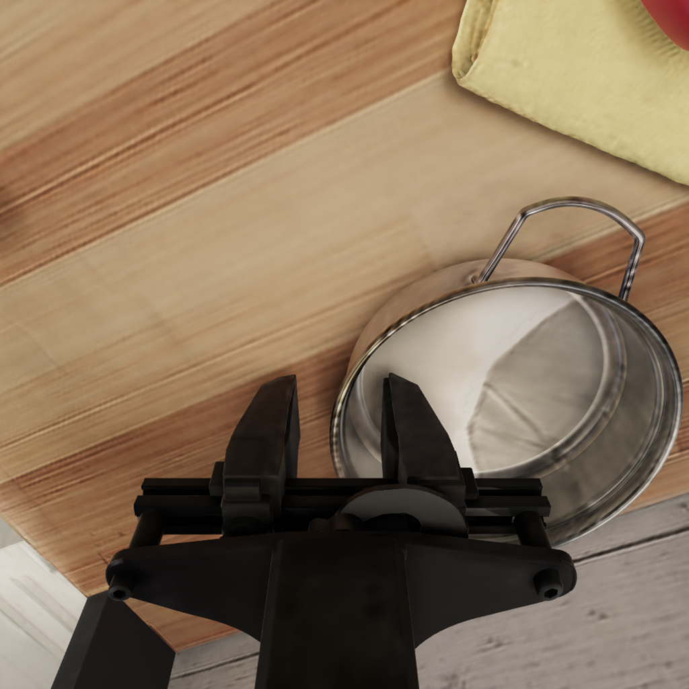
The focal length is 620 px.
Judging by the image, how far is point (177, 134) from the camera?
0.523 ft

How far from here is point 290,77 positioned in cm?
15.2

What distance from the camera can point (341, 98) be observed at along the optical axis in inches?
6.10

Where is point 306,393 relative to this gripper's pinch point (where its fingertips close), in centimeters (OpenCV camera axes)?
(-1.2, -0.3, 1.1)

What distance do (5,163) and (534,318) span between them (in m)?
0.154

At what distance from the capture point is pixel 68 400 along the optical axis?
202 millimetres

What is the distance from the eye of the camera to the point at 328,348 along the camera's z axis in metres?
0.192

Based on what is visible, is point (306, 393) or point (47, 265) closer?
point (47, 265)

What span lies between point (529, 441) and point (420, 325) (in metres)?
0.060

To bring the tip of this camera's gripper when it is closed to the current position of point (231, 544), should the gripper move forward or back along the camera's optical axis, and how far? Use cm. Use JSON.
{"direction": "back", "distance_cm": 5.9}

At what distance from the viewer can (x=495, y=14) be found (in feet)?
0.448

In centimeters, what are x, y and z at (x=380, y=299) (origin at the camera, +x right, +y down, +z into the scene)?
(1.1, -1.4, 18.4)

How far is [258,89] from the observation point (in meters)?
0.154

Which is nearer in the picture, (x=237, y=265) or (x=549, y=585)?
(x=549, y=585)

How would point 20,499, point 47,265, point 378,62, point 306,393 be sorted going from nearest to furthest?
point 378,62 → point 47,265 → point 306,393 → point 20,499

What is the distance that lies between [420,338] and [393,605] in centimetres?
9.1

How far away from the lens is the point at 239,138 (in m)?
0.160

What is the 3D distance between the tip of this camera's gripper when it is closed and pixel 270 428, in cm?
3.7

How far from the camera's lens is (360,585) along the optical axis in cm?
11.8

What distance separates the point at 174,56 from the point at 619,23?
0.342ft

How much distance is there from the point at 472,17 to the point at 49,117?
0.353 ft

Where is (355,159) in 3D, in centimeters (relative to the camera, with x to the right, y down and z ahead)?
(0.3, -4.9, 16.3)

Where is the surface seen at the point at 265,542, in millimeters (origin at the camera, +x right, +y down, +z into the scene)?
(-17, 42, 130)

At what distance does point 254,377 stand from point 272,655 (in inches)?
4.06

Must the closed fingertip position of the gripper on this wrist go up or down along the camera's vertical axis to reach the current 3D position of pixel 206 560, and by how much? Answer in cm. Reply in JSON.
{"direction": "down", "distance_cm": 2.7}

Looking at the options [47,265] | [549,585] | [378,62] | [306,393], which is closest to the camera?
[549,585]
